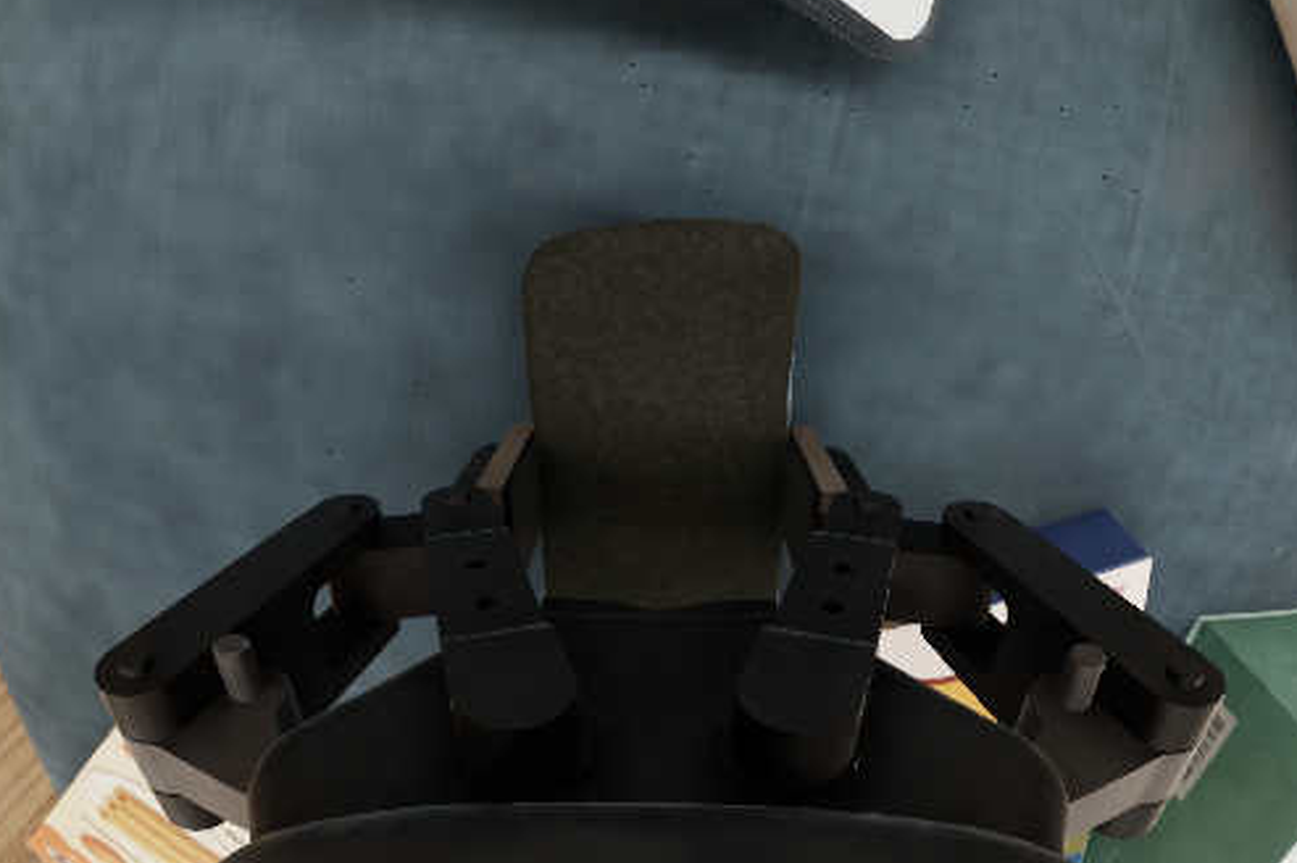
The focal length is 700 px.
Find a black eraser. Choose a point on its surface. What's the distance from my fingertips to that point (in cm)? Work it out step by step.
Where the fingertips would meet: pixel (662, 472), depth ≈ 15.4 cm
Black eraser: pixel (627, 309), depth ≈ 13.6 cm
Forward = object depth - fingertip depth = 13.6 - 15.4 = -1.8 cm
Right of the fingertips ≈ -0.6 cm
Down from the fingertips ≈ -3.6 cm
Distance = √(forward² + right² + down²) = √((-1.8)² + (-0.6)² + (-3.6)²) = 4.1 cm
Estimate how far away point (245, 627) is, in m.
0.072
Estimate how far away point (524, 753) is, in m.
0.053
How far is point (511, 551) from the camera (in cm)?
8.6
